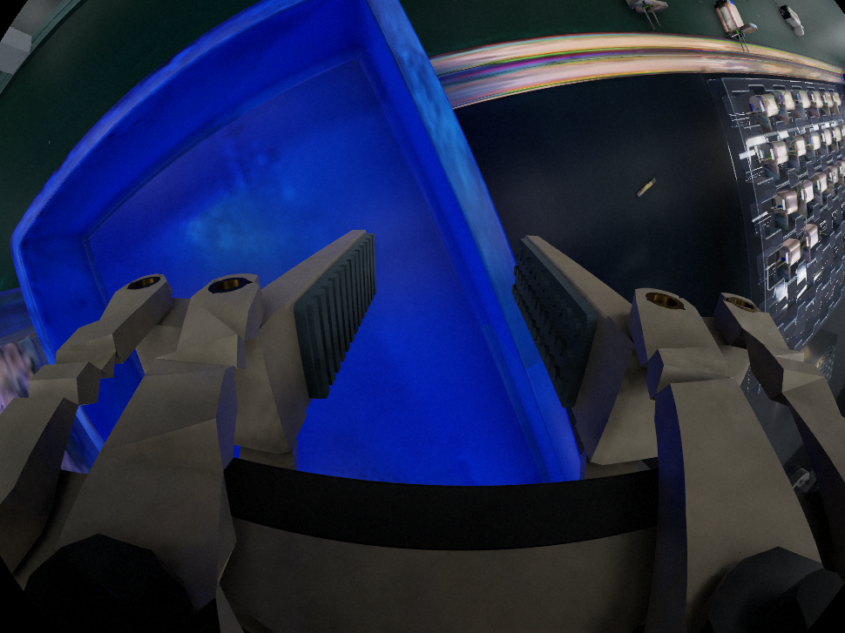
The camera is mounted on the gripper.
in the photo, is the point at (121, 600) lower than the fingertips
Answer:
yes
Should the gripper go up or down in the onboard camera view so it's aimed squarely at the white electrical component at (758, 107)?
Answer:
up
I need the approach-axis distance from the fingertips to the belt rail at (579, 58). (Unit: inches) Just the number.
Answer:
6.3
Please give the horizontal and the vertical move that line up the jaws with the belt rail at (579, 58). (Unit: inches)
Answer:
4.1 to the right / 4.8 up
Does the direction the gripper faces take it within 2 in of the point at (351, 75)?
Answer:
no
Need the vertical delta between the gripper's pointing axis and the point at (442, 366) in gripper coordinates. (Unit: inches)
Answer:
4.0 down
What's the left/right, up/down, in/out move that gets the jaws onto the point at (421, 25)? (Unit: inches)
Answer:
0.6 to the left / 5.3 up / 5.9 forward
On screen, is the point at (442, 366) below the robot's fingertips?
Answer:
yes
